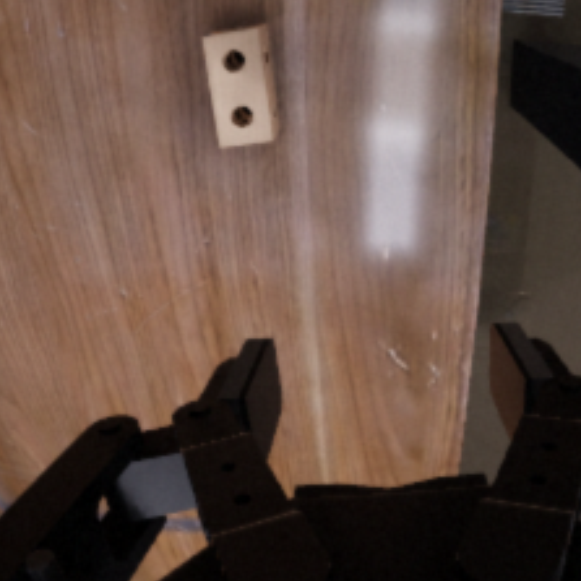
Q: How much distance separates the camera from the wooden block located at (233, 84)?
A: 29.1 centimeters.
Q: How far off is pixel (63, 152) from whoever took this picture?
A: 35.0 centimeters.
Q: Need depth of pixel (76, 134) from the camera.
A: 34.3 centimeters.
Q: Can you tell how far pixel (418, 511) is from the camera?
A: 8.0 centimeters.
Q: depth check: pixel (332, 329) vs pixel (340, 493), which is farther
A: Pixel (332, 329).
